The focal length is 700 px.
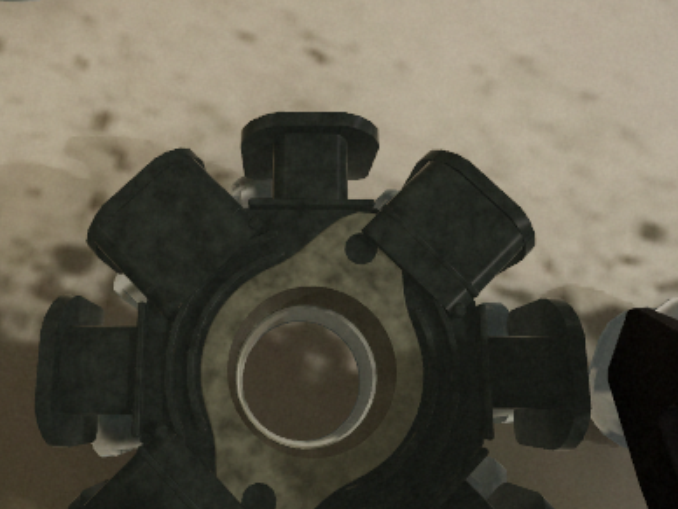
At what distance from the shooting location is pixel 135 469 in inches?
3.75

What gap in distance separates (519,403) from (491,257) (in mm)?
21

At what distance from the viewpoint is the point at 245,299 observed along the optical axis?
0.103m

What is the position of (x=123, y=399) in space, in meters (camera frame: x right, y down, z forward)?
(-0.031, 0.021, 0.099)

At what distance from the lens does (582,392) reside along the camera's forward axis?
0.102 metres

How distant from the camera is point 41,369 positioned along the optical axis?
0.096m

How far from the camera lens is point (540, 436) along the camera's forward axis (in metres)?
0.111

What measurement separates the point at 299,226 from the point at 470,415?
0.037 m

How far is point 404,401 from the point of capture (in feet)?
0.334

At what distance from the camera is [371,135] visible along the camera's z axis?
0.109m

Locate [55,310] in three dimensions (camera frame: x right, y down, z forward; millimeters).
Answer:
(-41, 8, 99)

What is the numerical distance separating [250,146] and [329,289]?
0.026 m

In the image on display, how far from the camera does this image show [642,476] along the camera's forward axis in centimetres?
10.5
